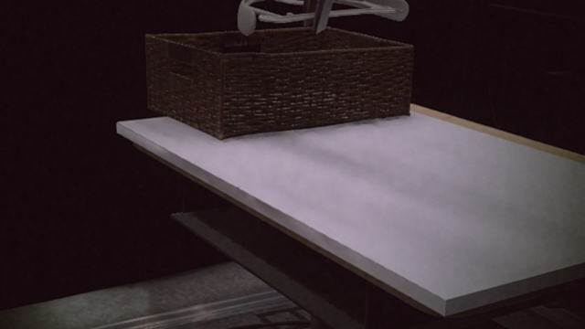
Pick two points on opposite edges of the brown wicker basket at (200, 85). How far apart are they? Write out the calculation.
Actual size ≈ 45.2 cm
Edges: (147, 89), (412, 76)
Size in the image = √((412 - 147)² + (89 - 76)²) = 265 px
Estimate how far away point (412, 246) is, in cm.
101.7
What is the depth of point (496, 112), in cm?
260.2
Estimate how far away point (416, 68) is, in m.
2.857
